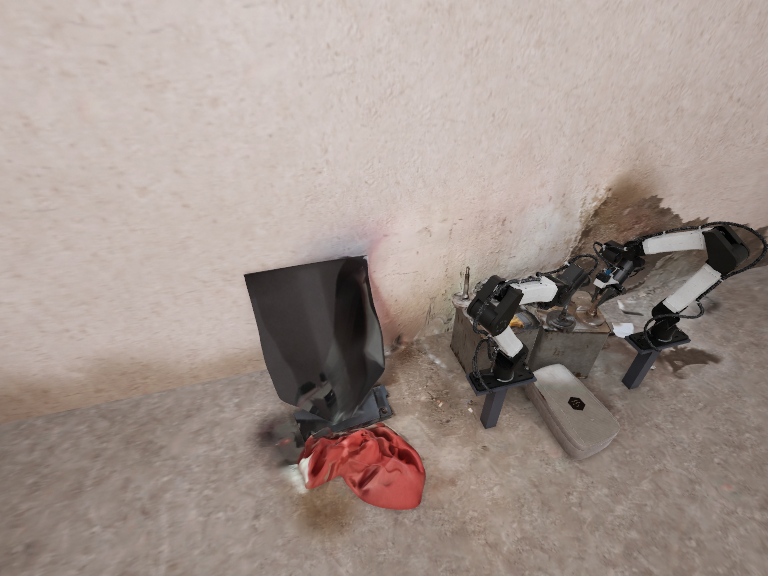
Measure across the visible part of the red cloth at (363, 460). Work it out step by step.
Physical size ≈ 41.2 cm
Endpoints: (305, 445), (425, 476)
Size in the image = √((425 - 305)² + (476 - 445)²) = 124 px
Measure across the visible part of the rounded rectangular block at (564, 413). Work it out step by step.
Physical size ≈ 20.1 cm
Endpoints: (548, 428), (589, 391)
Size in the image = √((589 - 548)² + (428 - 391)²) = 55 px
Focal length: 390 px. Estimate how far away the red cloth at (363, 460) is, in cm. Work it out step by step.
Depth = focal length × physical size / size in the image = 390 × 41.2 / 124 = 129.6 cm
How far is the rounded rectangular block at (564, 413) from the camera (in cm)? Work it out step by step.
Depth = focal length × physical size / size in the image = 390 × 20.1 / 55 = 142.5 cm
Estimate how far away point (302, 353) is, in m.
1.338
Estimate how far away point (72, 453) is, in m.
1.321
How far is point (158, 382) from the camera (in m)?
1.493
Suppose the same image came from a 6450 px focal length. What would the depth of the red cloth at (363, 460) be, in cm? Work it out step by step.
Depth = focal length × physical size / size in the image = 6450 × 41.2 / 124 = 2143.1 cm
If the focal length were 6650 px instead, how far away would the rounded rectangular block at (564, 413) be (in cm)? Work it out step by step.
Depth = focal length × physical size / size in the image = 6650 × 20.1 / 55 = 2430.3 cm
